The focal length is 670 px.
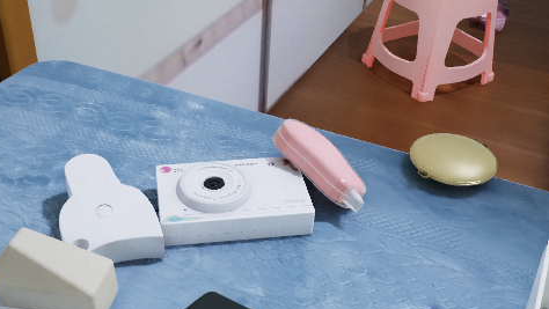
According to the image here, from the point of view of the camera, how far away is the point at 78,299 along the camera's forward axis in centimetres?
32.2

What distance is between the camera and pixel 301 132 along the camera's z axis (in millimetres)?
434

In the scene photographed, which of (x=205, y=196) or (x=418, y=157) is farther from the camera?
(x=418, y=157)

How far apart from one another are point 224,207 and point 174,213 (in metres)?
0.029

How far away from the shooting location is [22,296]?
329 mm

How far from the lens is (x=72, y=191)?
38.9cm

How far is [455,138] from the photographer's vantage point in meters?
0.470

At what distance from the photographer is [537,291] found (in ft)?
0.847

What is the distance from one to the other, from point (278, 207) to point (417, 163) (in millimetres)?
111

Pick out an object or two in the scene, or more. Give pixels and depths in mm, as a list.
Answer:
- gold round compact mirror (432, 149): 458 mm

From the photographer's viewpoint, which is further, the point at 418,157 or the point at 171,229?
the point at 418,157

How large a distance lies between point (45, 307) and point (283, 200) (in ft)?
0.488

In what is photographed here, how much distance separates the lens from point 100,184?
0.395 m

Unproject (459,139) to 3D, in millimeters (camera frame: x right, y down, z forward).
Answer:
(125, -10, 469)

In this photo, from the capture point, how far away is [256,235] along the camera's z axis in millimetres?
400

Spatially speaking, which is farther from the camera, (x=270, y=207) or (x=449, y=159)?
(x=449, y=159)

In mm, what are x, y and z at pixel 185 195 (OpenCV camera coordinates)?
(-52, 24, 395)

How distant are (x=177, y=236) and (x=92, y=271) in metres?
0.070
